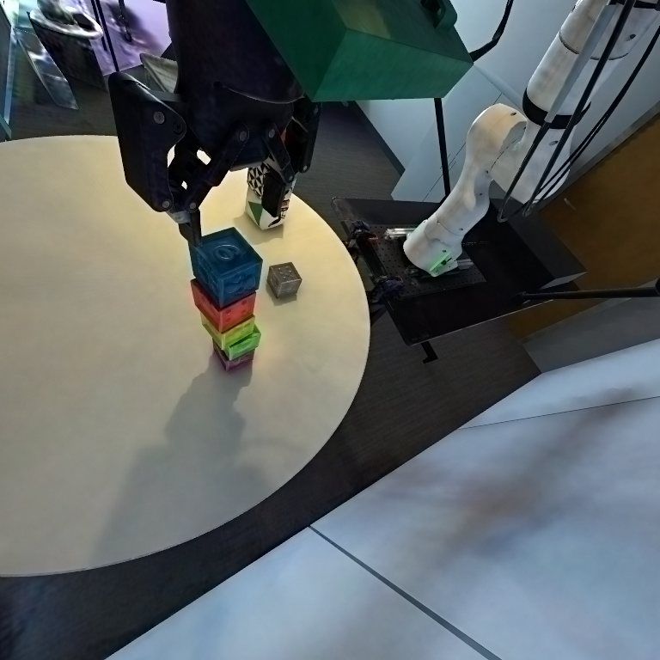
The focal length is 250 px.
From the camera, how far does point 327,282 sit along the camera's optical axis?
2.147 feet

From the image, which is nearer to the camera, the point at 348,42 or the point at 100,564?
the point at 348,42

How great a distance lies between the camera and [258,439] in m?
0.431

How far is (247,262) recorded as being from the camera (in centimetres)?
26.8

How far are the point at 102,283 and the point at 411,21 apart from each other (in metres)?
0.582

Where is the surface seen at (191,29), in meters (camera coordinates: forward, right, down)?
(0.116, -0.065, -0.140)

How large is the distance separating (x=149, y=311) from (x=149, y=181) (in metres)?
0.403

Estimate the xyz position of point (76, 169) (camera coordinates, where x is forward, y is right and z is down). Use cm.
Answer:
(55.4, -56.2, -35.6)

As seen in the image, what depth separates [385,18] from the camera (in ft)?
0.276

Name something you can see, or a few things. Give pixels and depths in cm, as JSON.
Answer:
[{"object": "green cube", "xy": [253, 339], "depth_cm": 42.0}, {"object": "grey cube", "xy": [283, 284], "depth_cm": 54.4}, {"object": "yellow cube", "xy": [229, 338], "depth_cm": 36.2}, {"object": "red cube", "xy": [247, 303], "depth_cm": 32.6}, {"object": "magenta cube", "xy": [224, 362], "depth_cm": 45.7}]

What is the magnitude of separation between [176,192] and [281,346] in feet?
1.250

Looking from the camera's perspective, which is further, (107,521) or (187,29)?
(107,521)

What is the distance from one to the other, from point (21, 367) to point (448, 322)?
949 mm

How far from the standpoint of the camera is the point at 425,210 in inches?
43.31

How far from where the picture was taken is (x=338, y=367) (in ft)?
1.801

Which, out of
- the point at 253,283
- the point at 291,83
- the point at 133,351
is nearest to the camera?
the point at 291,83

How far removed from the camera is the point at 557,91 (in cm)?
42.9

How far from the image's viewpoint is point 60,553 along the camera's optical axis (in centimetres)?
30.2
